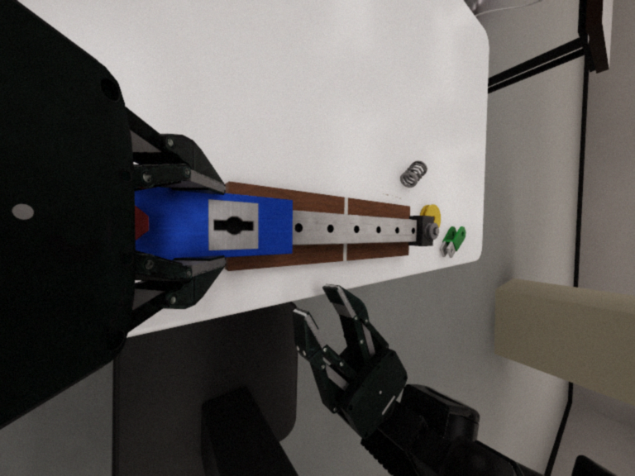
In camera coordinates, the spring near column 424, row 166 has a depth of 380 mm.
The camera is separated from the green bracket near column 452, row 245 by 465 mm.
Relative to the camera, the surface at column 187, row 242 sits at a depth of 140 mm.
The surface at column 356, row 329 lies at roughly 239 mm from the camera.
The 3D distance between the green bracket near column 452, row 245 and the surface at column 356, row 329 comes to 339 mm.
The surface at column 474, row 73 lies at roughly 545 mm from the camera.
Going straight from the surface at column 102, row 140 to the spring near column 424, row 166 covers 412 mm.
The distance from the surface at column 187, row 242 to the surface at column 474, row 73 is 736 mm.
